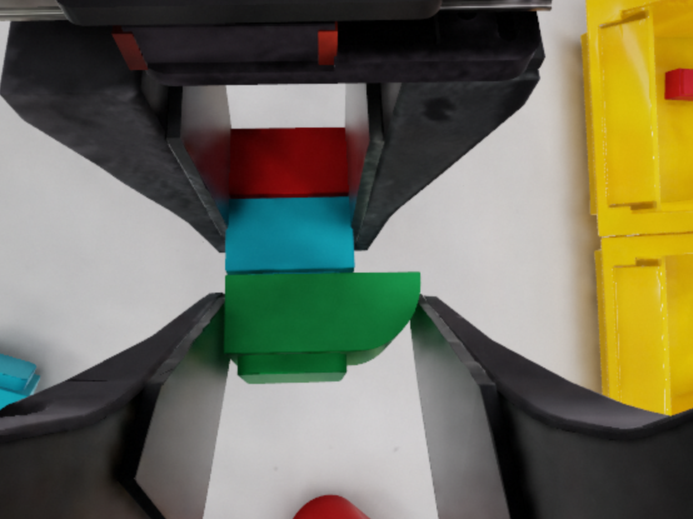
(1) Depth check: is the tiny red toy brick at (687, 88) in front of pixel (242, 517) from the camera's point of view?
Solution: no
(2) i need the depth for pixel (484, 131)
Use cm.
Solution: About 10.4 centimetres.
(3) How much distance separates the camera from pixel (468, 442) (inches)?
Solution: Looks like 3.9 inches.
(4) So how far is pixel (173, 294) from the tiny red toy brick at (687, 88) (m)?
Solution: Best guess: 0.306 metres.
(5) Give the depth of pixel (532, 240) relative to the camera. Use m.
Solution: I'd say 0.318 metres.
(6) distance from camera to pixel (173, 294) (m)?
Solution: That's 0.252 metres.
